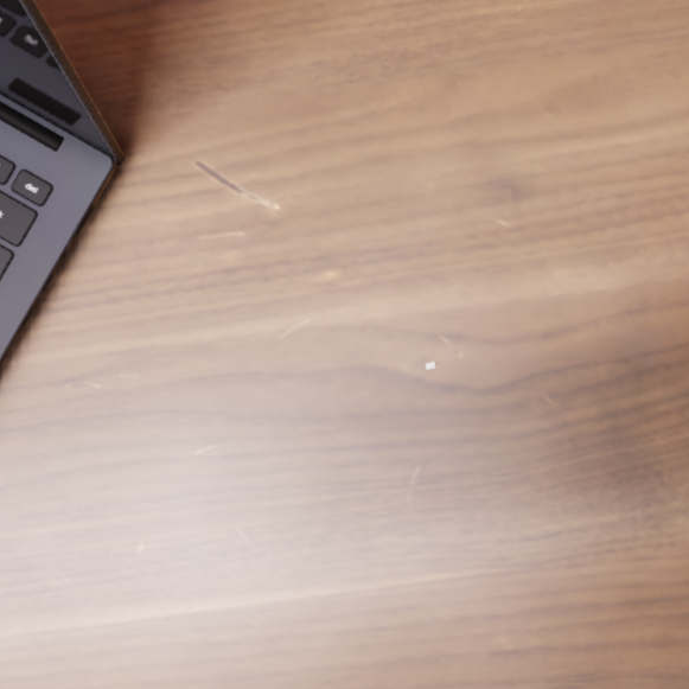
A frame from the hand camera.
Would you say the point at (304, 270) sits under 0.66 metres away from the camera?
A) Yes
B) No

A

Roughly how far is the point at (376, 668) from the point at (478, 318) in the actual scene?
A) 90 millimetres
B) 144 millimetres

B

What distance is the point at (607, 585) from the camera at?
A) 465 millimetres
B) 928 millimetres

A

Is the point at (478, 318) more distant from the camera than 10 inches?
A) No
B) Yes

B

